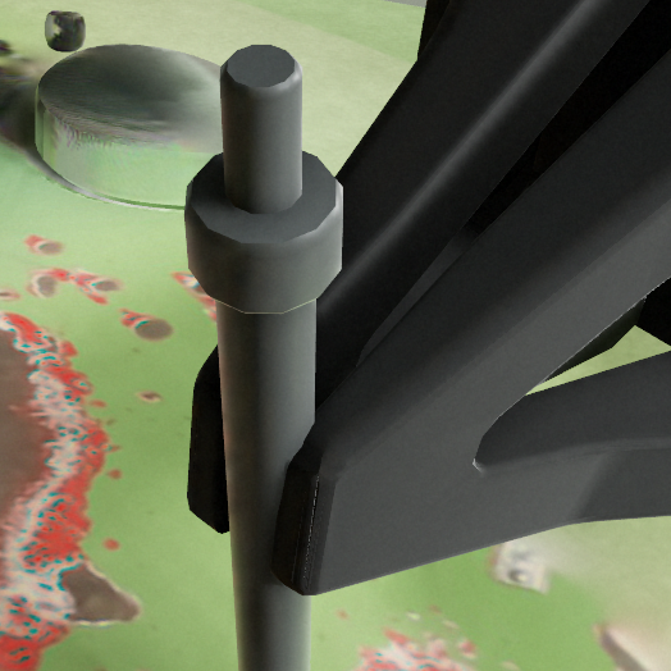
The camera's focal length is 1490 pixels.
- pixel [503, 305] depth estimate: 0.097 m
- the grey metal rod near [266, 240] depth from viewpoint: 0.078 m
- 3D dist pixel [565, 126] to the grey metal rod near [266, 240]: 0.072 m
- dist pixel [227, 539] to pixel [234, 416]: 0.231 m
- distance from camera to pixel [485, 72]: 0.107 m
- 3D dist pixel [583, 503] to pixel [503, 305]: 0.032 m
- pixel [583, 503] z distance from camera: 0.122 m
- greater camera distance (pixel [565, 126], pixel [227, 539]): pixel [227, 539]
